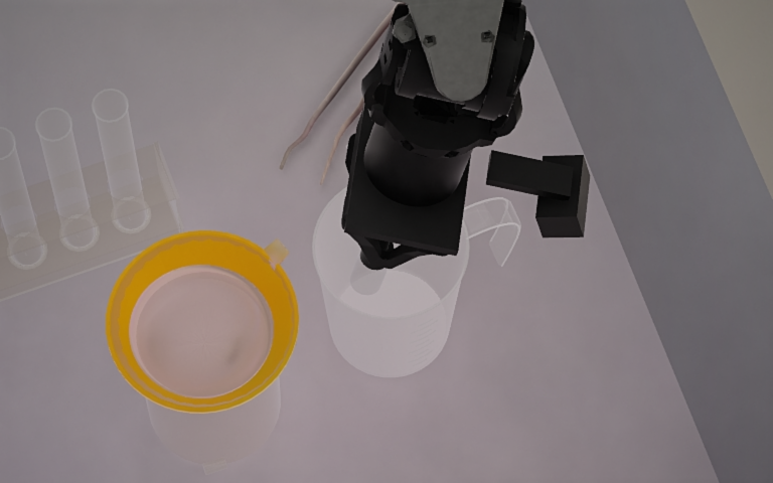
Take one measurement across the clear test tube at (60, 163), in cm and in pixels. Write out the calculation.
Real size ~ 2.0 cm
Endpoints: (46, 166), (78, 160)
Size in pixels = sqrt((78 - 46)**2 + (166 - 160)**2) = 33 px
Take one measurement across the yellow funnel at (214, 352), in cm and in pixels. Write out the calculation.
Real size ~ 10.7 cm
Endpoints: (106, 339), (287, 362)
Size in pixels = sqrt((287 - 106)**2 + (362 - 339)**2) = 182 px
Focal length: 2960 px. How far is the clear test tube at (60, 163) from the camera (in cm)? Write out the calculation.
Distance = focal length * real size / size in pixels = 2960 * 2.0 / 33 = 179.4 cm
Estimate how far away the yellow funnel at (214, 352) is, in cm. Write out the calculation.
Distance = focal length * real size / size in pixels = 2960 * 10.7 / 182 = 174.0 cm
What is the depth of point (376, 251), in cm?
174.7
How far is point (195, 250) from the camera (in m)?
1.764
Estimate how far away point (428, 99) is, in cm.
164.8
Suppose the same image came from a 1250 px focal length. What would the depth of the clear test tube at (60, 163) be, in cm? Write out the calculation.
Distance = focal length * real size / size in pixels = 1250 * 2.0 / 33 = 75.8 cm
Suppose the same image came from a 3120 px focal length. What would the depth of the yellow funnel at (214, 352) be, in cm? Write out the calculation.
Distance = focal length * real size / size in pixels = 3120 * 10.7 / 182 = 183.4 cm
